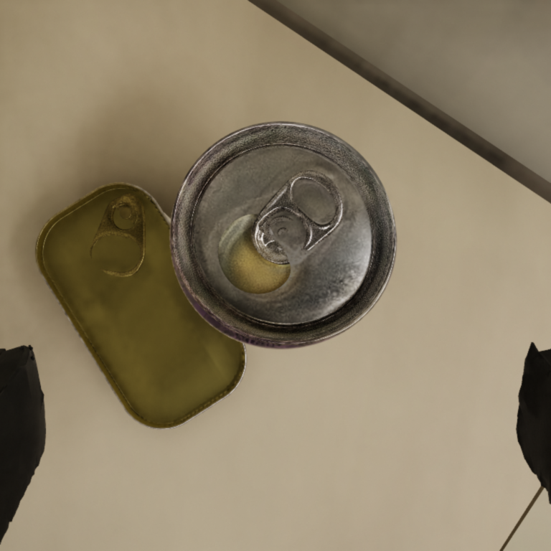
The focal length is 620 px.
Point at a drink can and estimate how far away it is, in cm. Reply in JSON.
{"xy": [323, 245], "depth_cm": 14.9}
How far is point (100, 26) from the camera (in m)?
0.309
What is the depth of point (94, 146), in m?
0.306
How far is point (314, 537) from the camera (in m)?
0.296
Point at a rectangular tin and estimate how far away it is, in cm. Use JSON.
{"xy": [84, 259], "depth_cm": 25.5}
